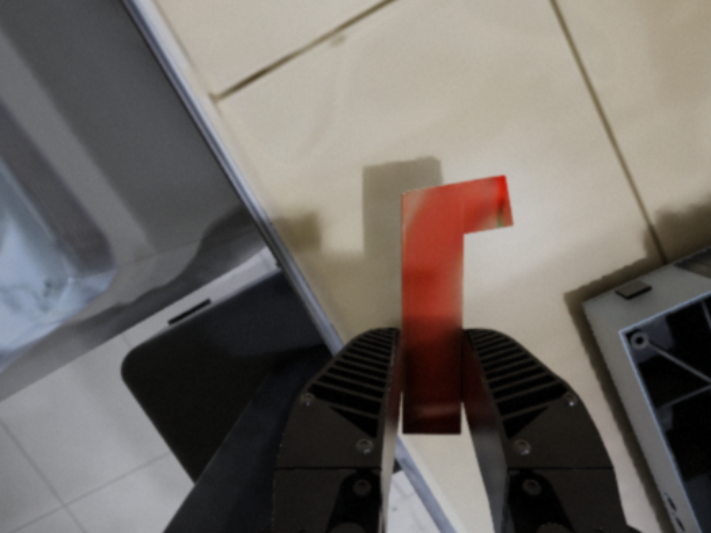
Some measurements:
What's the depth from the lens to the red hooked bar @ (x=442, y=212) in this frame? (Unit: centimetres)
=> About 13.8 centimetres.
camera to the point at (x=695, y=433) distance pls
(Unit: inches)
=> Close to 8.2 inches.
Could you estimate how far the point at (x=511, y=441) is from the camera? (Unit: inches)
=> Approximately 3.8 inches.
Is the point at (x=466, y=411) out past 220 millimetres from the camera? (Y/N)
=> N
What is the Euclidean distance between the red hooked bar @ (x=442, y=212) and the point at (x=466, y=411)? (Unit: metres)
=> About 0.063 metres apart.
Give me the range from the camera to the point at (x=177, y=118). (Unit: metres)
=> It's about 0.493 metres away.
